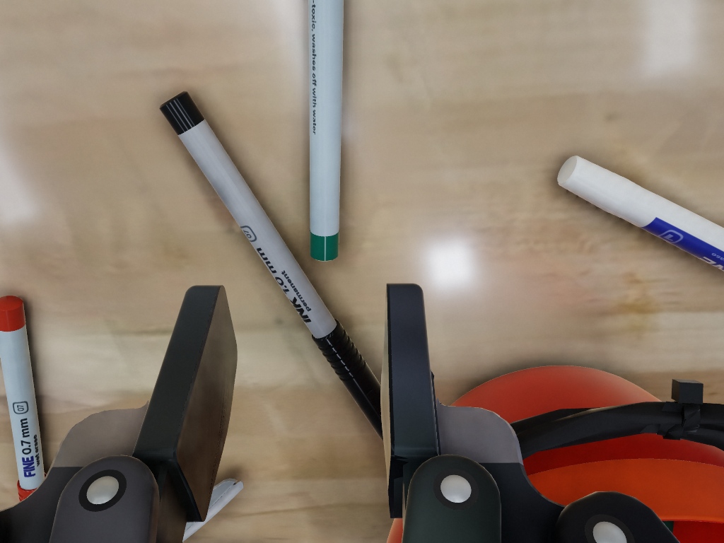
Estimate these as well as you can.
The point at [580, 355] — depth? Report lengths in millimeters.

216

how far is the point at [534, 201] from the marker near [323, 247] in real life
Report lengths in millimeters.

68

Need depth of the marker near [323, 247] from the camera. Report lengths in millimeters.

185

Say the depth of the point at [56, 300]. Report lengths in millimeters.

208

